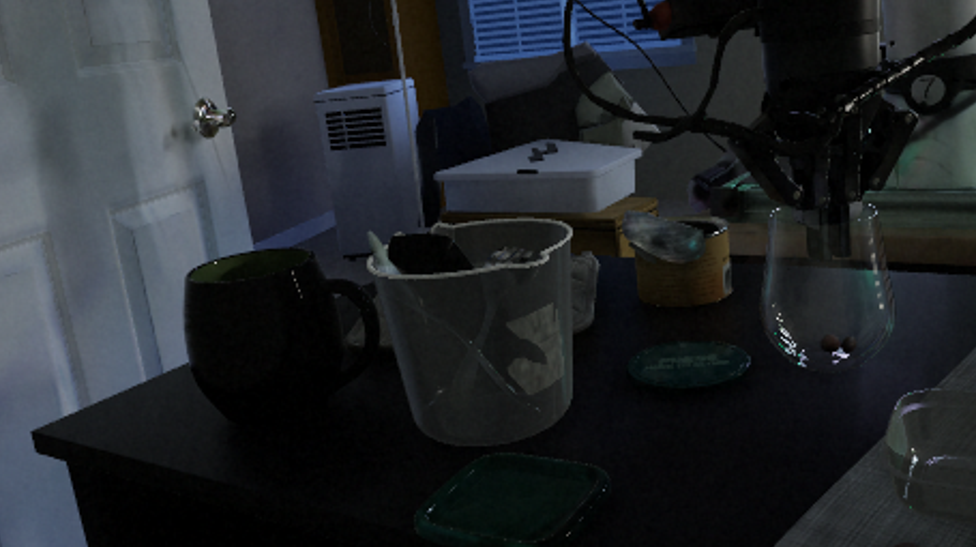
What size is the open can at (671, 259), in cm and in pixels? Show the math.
Actual size ≈ 8.1 cm
Endpoints: (634, 259), (728, 259)
Size in the image = 728 − 634 = 94 px
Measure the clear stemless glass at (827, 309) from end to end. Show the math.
Actual size ≈ 10.0 cm
Endpoints: (825, 225), (829, 370)
Size in the image = √((829 − 825)² + (370 − 225)²) = 145 px
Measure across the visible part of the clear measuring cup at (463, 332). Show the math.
Actual size ≈ 11.4 cm
Endpoints: (388, 332), (572, 332)
Size in the image = 572 − 388 = 184 px
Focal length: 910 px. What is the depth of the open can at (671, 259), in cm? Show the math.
Depth = focal length × actual size ÷ size in the image = 910 × 8.1 ÷ 94 = 78.4 cm
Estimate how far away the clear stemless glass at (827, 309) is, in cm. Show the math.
Depth = focal length × actual size ÷ size in the image = 910 × 10.0 ÷ 145 = 62.8 cm
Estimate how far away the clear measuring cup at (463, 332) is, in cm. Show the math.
Depth = focal length × actual size ÷ size in the image = 910 × 11.4 ÷ 184 = 56.4 cm
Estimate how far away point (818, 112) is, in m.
0.584
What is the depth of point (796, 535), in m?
0.437
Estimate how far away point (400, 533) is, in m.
0.483
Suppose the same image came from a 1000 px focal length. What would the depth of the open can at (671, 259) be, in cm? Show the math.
Depth = focal length × actual size ÷ size in the image = 1000 × 8.1 ÷ 94 = 86.2 cm
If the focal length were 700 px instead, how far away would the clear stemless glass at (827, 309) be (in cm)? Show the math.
Depth = focal length × actual size ÷ size in the image = 700 × 10.0 ÷ 145 = 48.3 cm
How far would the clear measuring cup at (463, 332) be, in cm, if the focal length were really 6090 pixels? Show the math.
Depth = focal length × actual size ÷ size in the image = 6090 × 11.4 ÷ 184 = 377.3 cm
